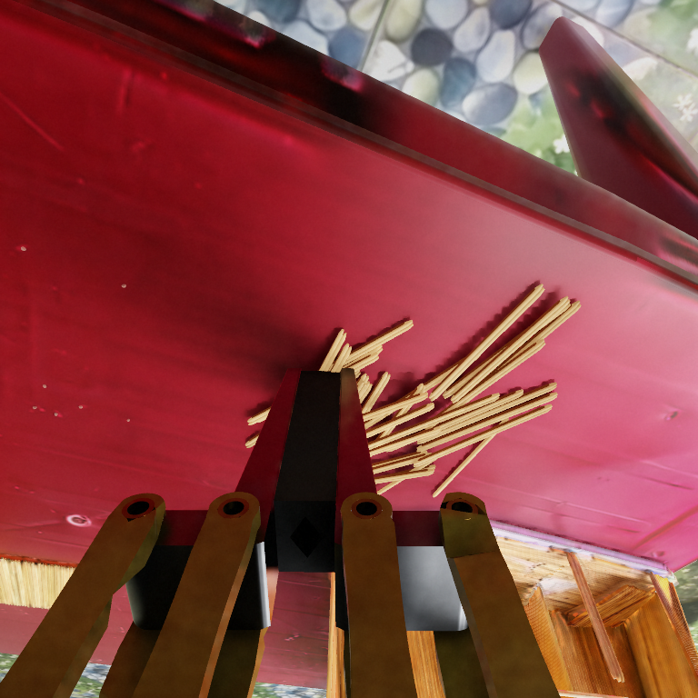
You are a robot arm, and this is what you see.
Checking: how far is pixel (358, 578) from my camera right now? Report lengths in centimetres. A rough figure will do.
About 8 centimeters from the camera.
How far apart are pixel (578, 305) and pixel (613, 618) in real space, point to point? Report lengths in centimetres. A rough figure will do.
23 centimeters or so.
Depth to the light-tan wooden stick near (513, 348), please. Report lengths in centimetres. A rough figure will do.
17 centimeters from the camera.
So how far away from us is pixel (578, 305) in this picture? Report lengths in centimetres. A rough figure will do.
Its depth is about 16 centimeters.
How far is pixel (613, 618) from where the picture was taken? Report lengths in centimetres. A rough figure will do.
That's 29 centimeters.
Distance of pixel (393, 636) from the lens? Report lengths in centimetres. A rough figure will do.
It's roughly 7 centimeters from the lens.
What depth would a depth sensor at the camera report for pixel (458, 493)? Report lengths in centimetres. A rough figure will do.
About 10 centimeters.
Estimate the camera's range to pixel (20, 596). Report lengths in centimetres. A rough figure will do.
Maybe 30 centimeters.
